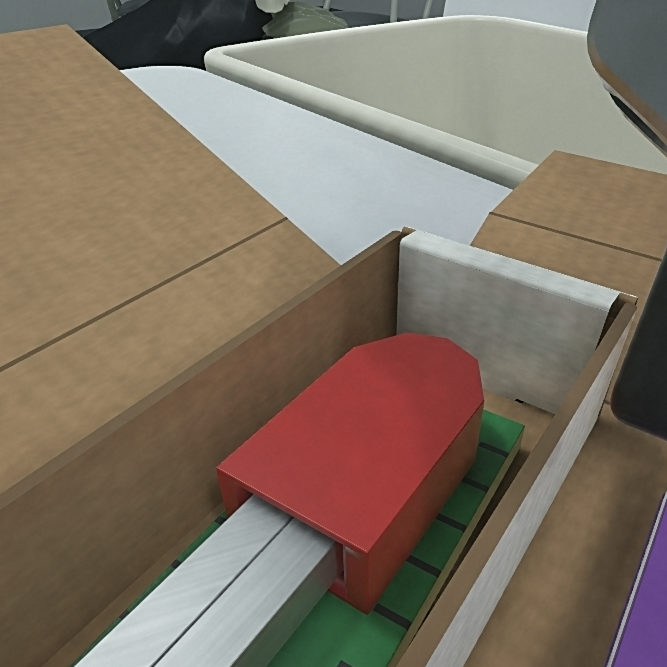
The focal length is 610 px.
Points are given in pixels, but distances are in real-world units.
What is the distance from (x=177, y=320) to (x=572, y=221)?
0.362 feet

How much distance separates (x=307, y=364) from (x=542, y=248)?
0.268 ft

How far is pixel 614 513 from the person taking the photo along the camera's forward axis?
11.3cm

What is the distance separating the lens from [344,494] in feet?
0.290

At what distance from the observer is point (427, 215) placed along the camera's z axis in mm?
232

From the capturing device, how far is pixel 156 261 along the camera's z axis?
0.151 metres

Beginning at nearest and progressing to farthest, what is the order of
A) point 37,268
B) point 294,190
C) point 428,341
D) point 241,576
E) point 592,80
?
point 241,576 → point 428,341 → point 37,268 → point 294,190 → point 592,80

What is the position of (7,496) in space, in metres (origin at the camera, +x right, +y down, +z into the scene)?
(-0.041, 0.021, 0.082)

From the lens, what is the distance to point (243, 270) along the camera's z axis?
159 millimetres

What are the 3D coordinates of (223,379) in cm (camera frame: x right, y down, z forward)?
(-1.8, 0.8, 10.7)

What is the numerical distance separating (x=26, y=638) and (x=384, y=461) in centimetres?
5.7

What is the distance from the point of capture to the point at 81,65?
185 mm

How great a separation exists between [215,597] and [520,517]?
42mm

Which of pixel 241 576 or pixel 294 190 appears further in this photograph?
pixel 294 190

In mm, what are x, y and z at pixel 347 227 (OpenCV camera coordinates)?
(6, -39, 225)

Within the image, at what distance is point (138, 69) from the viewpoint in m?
0.420

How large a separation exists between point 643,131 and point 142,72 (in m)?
0.412

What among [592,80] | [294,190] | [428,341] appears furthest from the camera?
[592,80]

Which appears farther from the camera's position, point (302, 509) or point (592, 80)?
point (592, 80)

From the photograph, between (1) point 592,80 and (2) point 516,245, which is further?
(1) point 592,80

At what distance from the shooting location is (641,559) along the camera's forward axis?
0.101 meters

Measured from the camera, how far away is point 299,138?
0.307 meters

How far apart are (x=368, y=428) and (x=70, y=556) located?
48 mm
